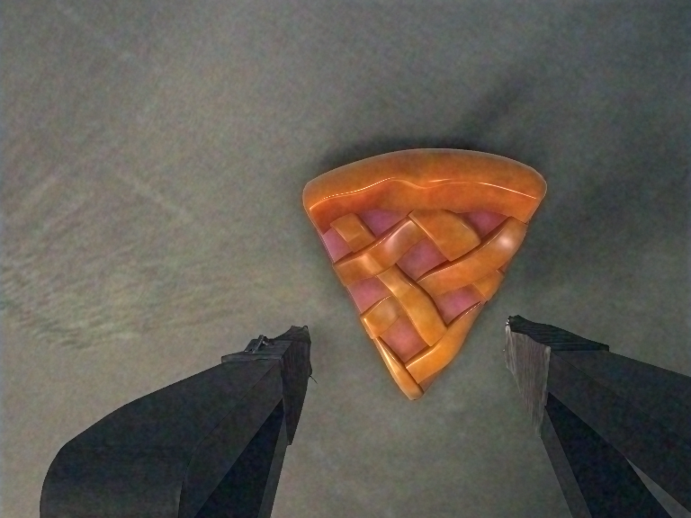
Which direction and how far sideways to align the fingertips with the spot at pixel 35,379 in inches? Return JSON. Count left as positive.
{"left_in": 4.6}
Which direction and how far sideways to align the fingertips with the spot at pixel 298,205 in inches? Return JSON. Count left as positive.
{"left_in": 1.2}
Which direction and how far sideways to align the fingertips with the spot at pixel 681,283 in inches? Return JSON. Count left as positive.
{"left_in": -3.0}
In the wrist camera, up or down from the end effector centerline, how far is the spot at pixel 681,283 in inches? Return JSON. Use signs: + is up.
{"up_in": 0.3}
